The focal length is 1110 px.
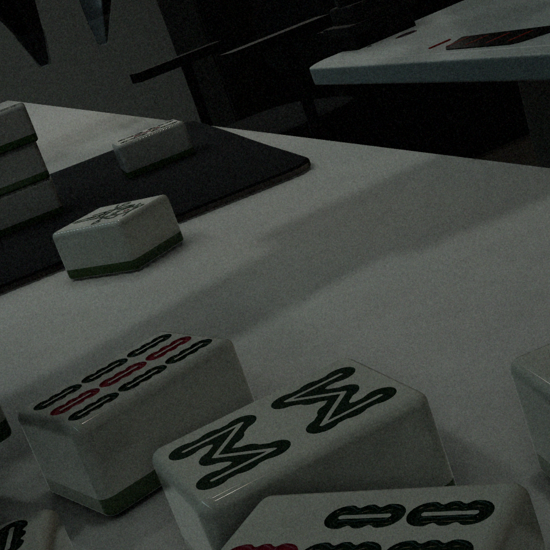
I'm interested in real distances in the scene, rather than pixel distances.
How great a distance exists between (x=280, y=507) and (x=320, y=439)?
0.80 inches

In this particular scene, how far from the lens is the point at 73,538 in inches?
9.22

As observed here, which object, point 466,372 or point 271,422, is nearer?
point 271,422

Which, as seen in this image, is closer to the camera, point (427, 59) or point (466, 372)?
point (466, 372)

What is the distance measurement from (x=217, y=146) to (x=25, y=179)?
0.122 meters

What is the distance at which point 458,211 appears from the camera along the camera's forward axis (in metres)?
0.372

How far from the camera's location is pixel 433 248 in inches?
13.48

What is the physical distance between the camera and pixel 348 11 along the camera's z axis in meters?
0.997

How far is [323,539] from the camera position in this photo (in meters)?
0.153

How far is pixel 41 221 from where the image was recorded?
0.633 metres

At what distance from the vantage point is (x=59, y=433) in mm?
237

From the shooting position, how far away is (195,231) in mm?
488

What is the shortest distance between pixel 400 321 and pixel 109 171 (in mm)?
484

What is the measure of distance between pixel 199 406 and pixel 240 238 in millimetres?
204

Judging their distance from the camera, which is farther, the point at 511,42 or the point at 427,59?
the point at 427,59

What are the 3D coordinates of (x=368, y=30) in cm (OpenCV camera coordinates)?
(8.4, -22.0, 99.9)

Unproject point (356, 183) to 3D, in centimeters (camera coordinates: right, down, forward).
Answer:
(3.4, -3.8, 46.7)
